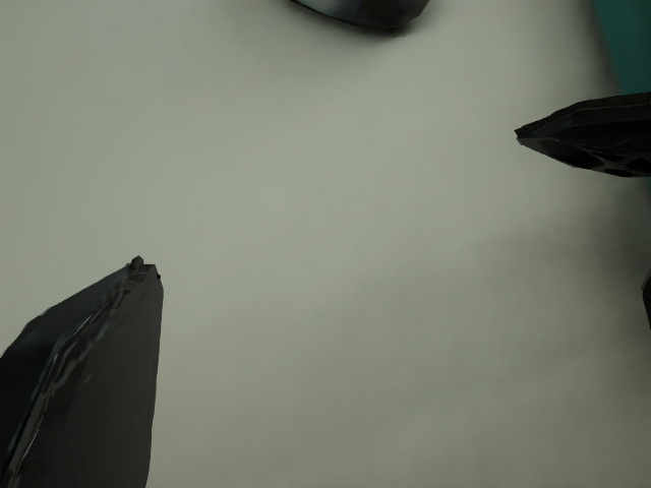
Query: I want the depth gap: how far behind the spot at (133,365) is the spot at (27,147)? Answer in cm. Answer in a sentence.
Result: That's about 20.5 cm.
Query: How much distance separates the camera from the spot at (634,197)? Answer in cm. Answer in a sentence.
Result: I'd estimate 29.3 cm.
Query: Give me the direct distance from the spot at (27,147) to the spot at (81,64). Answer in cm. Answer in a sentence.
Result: My estimate is 5.2 cm.
